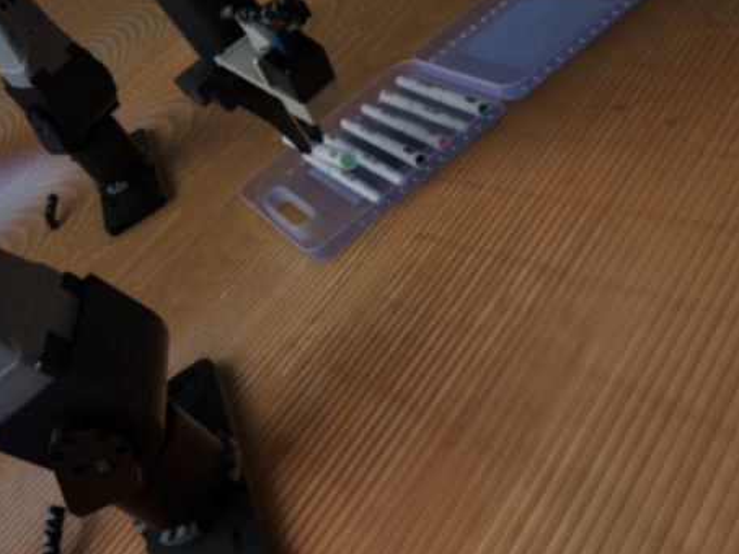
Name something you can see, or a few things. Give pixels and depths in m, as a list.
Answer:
- marker (447, 119): 0.545 m

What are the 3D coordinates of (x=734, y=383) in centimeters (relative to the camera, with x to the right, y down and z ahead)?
(18.0, 5.3, 30.9)

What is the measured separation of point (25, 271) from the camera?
0.297m

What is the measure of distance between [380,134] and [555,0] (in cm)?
22.8

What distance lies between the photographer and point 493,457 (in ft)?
1.112

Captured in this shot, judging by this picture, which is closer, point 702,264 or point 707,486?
point 707,486

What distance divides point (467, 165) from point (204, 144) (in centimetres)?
35.5

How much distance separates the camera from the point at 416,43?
27.20 inches

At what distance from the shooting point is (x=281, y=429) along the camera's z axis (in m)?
0.415

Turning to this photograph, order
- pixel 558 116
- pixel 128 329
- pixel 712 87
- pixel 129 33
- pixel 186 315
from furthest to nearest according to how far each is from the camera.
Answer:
pixel 129 33 > pixel 186 315 > pixel 558 116 > pixel 712 87 > pixel 128 329

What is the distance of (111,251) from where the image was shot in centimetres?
66.7

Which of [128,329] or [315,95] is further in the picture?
[315,95]

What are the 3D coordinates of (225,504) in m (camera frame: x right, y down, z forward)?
(-0.084, 0.133, 0.381)

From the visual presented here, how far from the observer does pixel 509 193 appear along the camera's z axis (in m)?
0.471

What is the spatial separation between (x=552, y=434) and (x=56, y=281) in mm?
256

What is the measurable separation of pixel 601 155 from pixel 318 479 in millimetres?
295

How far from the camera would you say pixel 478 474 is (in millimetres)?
336

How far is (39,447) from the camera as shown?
30.5 cm
